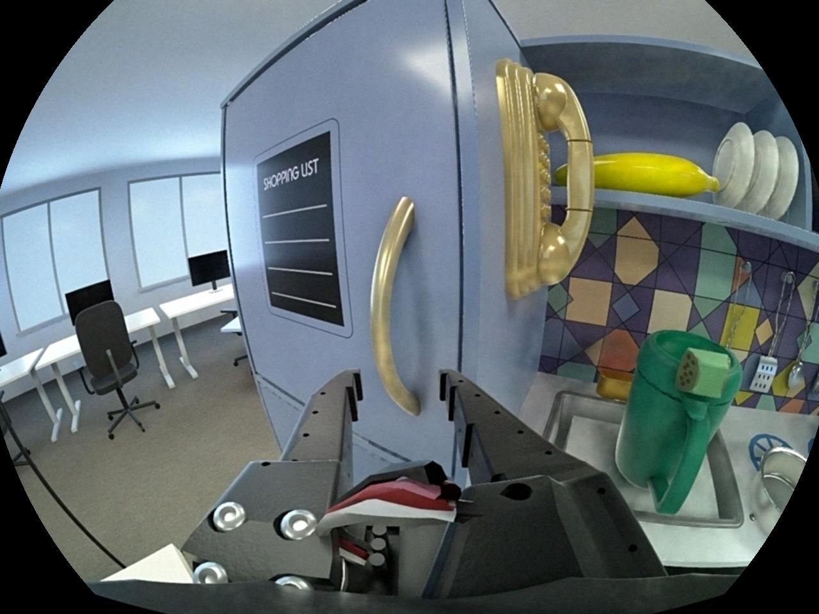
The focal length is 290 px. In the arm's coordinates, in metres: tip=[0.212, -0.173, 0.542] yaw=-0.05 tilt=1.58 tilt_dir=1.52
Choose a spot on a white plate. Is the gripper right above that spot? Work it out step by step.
White plate: at (722, 196)
Going straight down, the gripper lands: below the image
Gap right in the image ≈ 0.266 m
Gap up in the image ≈ 0.055 m
Image right, in the arm's axes = (cos(yaw), sin(yaw)) = (cos(-0.05), sin(-0.05)) = (0.999, -0.050)
Image up, in the arm's axes = (-sin(yaw), cos(yaw)) = (0.050, 0.999)
Move = gap right * image right + gap up * image up = 0.266 * (0.999, -0.050) + 0.055 * (0.050, 0.999) = (0.268, 0.042) m
Goal = tip + move = (0.212, -0.173) + (0.268, 0.042) = (0.480, -0.131) m
Distance to move = sqrt(0.268^2 + 0.042^2) = 0.271 m
Lined up (within 0.02 m)? 0.271 >= 0.02, so no
